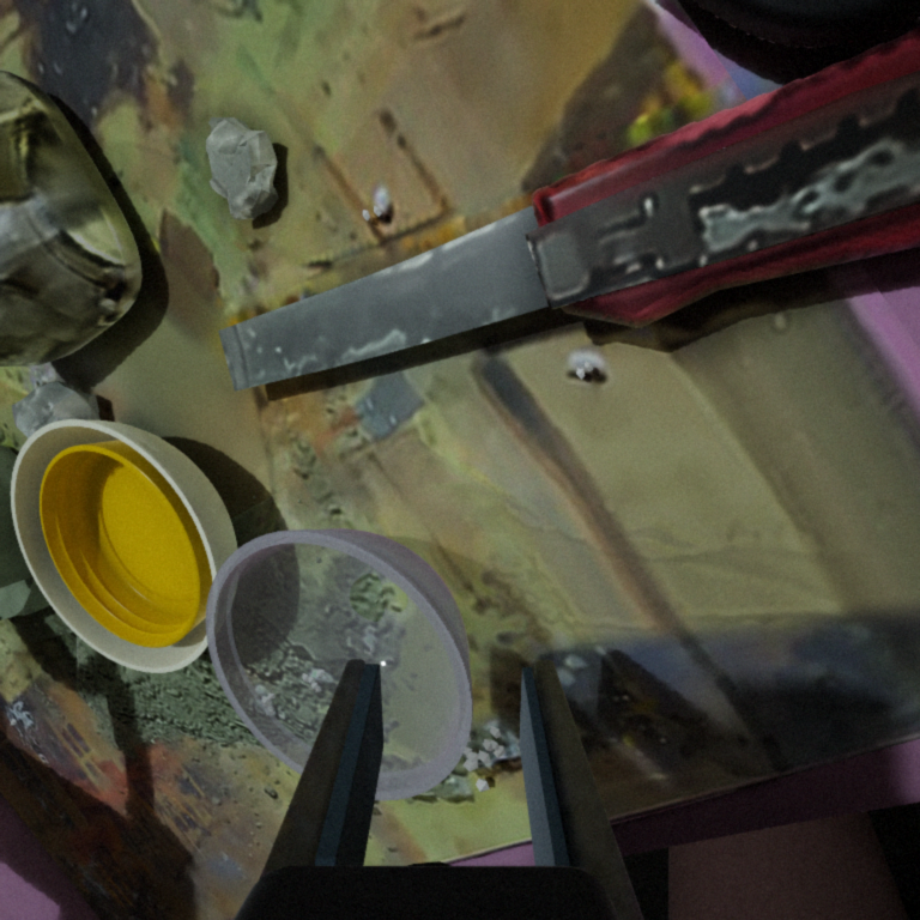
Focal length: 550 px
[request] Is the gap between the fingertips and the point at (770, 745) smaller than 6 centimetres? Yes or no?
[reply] No
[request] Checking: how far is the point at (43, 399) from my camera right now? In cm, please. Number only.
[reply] 17.5
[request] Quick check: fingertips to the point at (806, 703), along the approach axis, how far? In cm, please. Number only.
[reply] 1.1
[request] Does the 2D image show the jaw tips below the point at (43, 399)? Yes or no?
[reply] Yes
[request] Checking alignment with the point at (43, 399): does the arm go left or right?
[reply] left
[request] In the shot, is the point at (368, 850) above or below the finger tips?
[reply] Below
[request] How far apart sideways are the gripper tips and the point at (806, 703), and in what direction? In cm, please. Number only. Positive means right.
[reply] 8.5
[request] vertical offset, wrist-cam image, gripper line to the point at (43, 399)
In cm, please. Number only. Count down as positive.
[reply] -5.3
